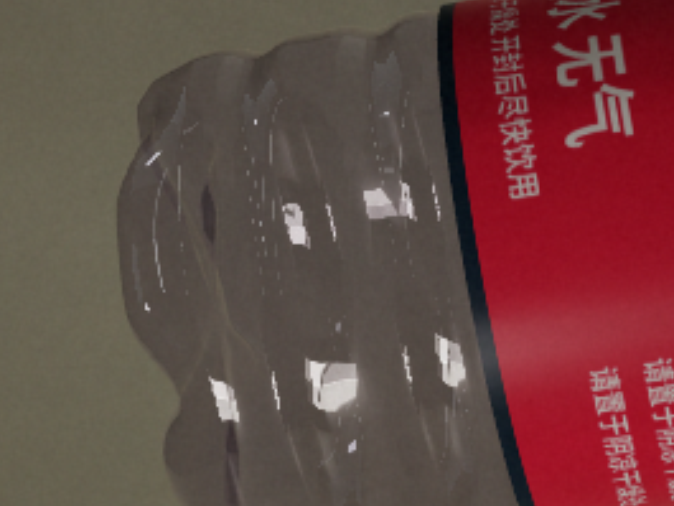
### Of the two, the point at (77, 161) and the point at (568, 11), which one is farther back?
the point at (77, 161)

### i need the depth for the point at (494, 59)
That's 23.4 centimetres.

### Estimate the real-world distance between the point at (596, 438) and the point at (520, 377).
About 1.1 centimetres, straight-line.

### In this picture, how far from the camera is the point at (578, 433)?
About 23.0 centimetres from the camera.

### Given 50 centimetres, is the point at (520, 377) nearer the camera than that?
Yes

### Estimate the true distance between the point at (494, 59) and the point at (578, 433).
They're about 4.1 centimetres apart.

